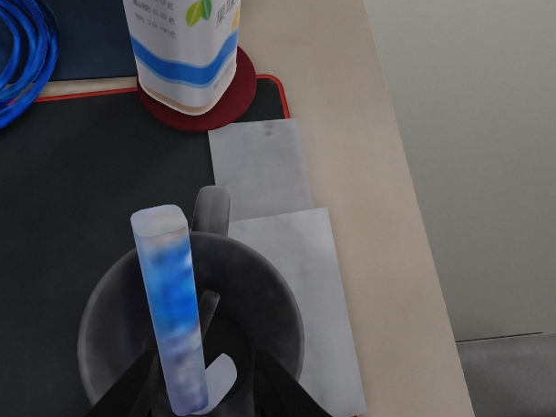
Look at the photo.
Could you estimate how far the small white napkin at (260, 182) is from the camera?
294 millimeters
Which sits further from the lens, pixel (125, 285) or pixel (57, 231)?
pixel (57, 231)
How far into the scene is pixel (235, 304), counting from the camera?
228 millimeters
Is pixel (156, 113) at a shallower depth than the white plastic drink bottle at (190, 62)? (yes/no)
no
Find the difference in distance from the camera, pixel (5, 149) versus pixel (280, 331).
94 millimeters
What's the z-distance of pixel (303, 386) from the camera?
244 millimeters
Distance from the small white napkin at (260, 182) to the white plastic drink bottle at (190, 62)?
87 millimeters
